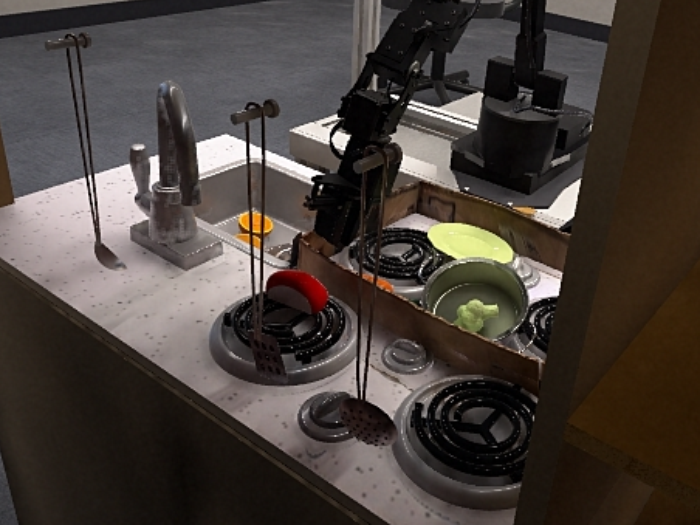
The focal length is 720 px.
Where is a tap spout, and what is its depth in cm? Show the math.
Pixel: (177, 149)
Opposite edges: (172, 82), (181, 204)
Size in pixels = √((181 − 172)² + (204 − 82)²) = 122 px
Real size ≈ 10.7 cm
Distance from the camera = focal length × real size / size in pixels = 720 × 10.7 / 122 = 63.1 cm
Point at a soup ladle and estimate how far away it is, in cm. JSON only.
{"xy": [101, 251], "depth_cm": 60.4}
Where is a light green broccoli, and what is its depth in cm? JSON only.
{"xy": [468, 312], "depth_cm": 62.3}
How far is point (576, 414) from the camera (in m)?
0.355
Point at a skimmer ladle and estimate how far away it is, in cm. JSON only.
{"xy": [378, 423], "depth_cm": 45.8}
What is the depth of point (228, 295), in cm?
67.5
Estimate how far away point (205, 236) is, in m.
0.735
